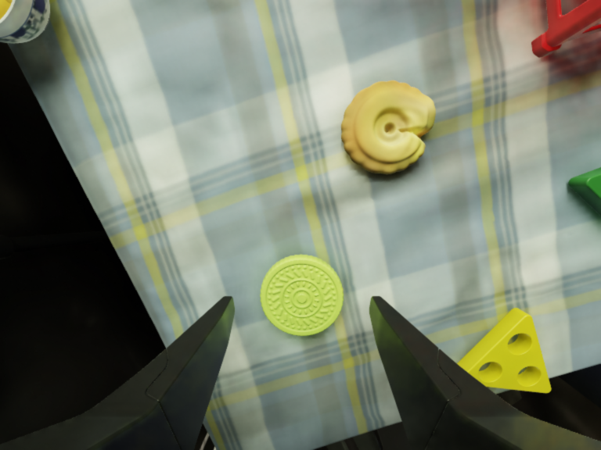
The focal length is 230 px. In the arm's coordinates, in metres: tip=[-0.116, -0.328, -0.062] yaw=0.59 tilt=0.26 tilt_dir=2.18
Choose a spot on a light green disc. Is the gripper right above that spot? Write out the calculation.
Light green disc: pixel (289, 291)
Where the gripper would land: (301, 297)
Gap right in the picture ≈ -0.006 m
Gap up in the picture ≈ 0.003 m
Picture right, in the arm's axes = (cos(yaw), sin(yaw)) = (cos(0.59), sin(0.59)) = (0.831, 0.556)
Picture up, in the arm's axes = (-sin(yaw), cos(yaw)) = (-0.556, 0.831)
Move = gap right · picture right + gap up · picture up = -0.006 · (0.831, 0.556) + 0.003 · (-0.556, 0.831) = (-0.007, -0.001) m
Target = tip + move = (-0.116, -0.328) + (-0.007, -0.001) = (-0.123, -0.329) m
Length of the move = √((-0.007)² + (-0.001)²) = 0.007 m
Lined up (within 0.02 m)? 0.007 < 0.02, so yes
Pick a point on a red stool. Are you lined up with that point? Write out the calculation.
Red stool: pixel (584, 19)
Where the gripper would land: (301, 297)
Gap right in the picture ≈ 0.108 m
Gap up in the picture ≈ 0.119 m
Picture right, in the arm's axes = (cos(yaw), sin(yaw)) = (cos(0.59), sin(0.59)) = (0.831, 0.556)
Picture up, in the arm's axes = (-sin(yaw), cos(yaw)) = (-0.556, 0.831)
Move = gap right · picture right + gap up · picture up = 0.108 · (0.831, 0.556) + 0.119 · (-0.556, 0.831) = (0.024, 0.159) m
Target = tip + move = (-0.116, -0.328) + (0.024, 0.159) = (-0.092, -0.169) m
Length of the move = √(0.024² + 0.159²) = 0.161 m
Lined up (within 0.02 m)? 0.161 ≥ 0.02, so no
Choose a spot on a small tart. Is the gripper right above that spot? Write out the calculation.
Small tart: pixel (373, 123)
Where the gripper would land: (301, 297)
Gap right in the picture ≈ 0.032 m
Gap up in the picture ≈ 0.084 m
Picture right, in the arm's axes = (cos(yaw), sin(yaw)) = (cos(0.59), sin(0.59)) = (0.831, 0.556)
Picture up, in the arm's axes = (-sin(yaw), cos(yaw)) = (-0.556, 0.831)
Move = gap right · picture right + gap up · picture up = 0.032 · (0.831, 0.556) + 0.084 · (-0.556, 0.831) = (-0.020, 0.088) m
Target = tip + move = (-0.116, -0.328) + (-0.020, 0.088) = (-0.136, -0.240) m
Length of the move = √((-0.020)² + 0.088²) = 0.090 m
Lined up (within 0.02 m)? 0.090 ≥ 0.02, so no
